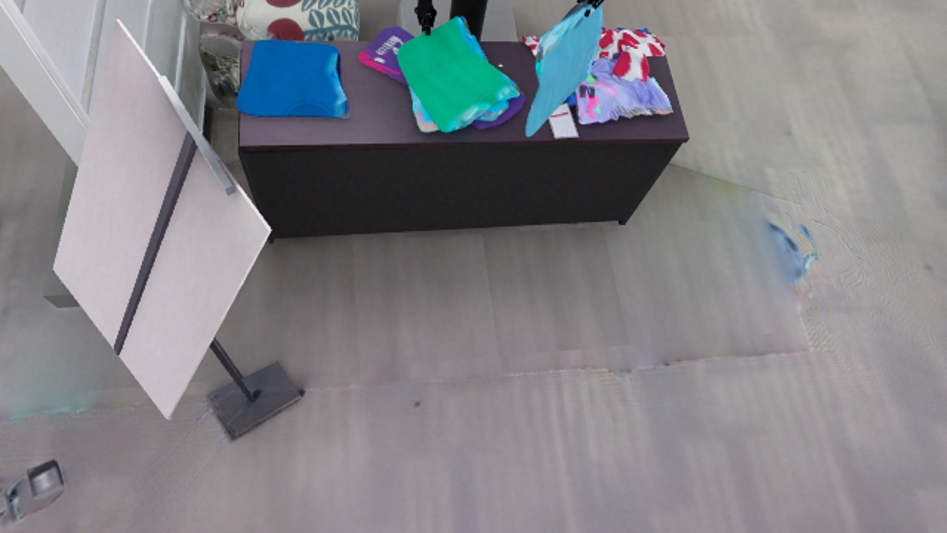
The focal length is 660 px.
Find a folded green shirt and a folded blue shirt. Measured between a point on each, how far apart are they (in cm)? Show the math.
Folded green shirt: pixel (460, 88), depth ≈ 204.3 cm
Folded blue shirt: pixel (273, 68), depth ≈ 201.4 cm
Difference across the image ≈ 57.8 cm
Depth difference = 204.3 - 201.4 = 2.9 cm
Total distance = √(difference across the image² + depth difference²) = √(57.8² + 2.9²) = 57.9 cm
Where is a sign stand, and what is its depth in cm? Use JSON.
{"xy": [157, 256], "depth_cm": 128.5}
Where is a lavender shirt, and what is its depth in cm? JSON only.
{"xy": [605, 104], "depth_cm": 207.9}
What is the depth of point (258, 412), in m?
2.18
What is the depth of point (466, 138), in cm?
200.9
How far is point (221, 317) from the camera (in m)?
1.21
